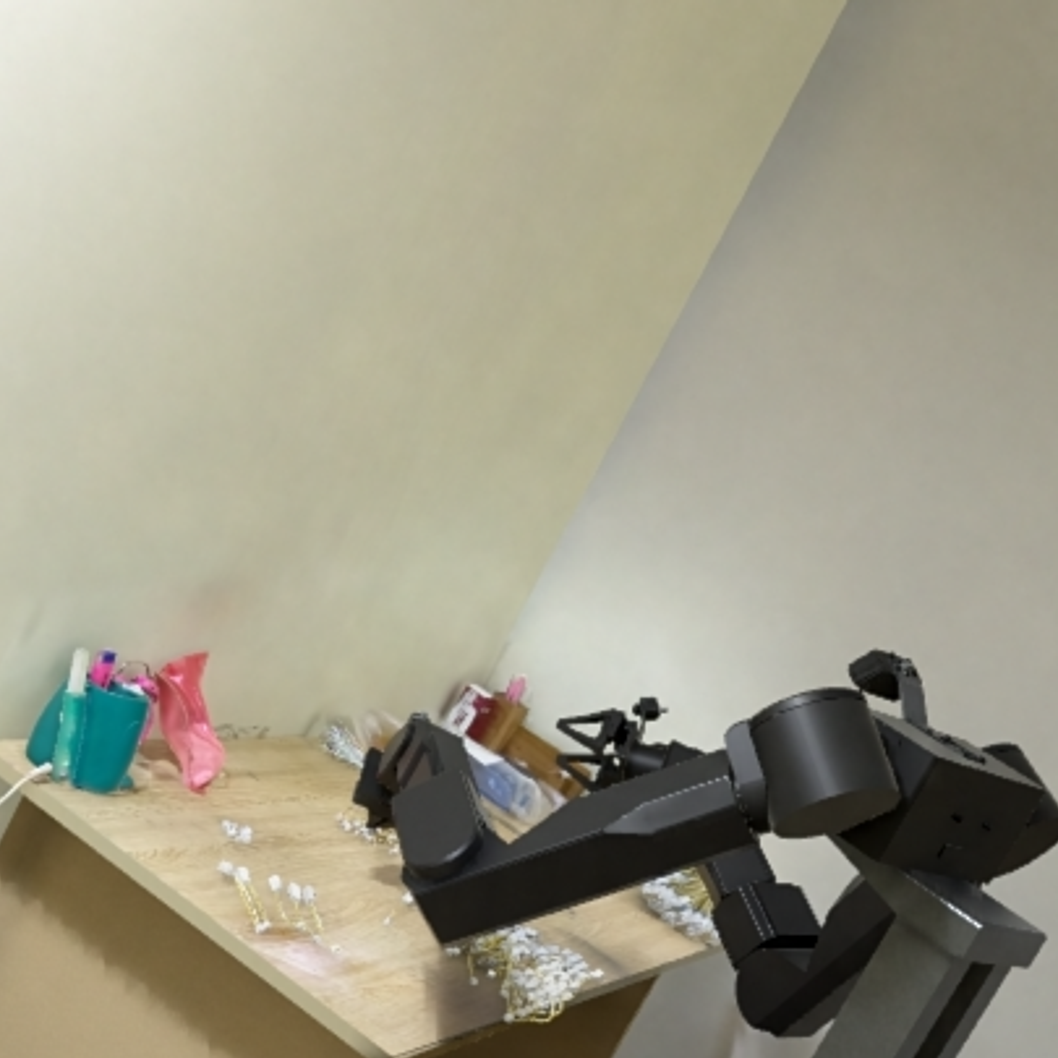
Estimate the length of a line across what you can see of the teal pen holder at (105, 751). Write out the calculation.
Physical size ≈ 11.6 cm
Edges: (36, 719), (138, 744)
Size in the image = sqrt((138 - 36)^2 + (744 - 719)^2) = 105 px
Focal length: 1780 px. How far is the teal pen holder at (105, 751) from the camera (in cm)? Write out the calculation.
Distance = focal length * physical size / size in the image = 1780 * 11.6 / 105 = 196.6 cm
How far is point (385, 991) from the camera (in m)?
1.88
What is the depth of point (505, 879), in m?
1.68
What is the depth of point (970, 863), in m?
1.81
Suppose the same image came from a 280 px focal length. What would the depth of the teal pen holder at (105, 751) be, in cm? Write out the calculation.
Distance = focal length * physical size / size in the image = 280 * 11.6 / 105 = 30.9 cm
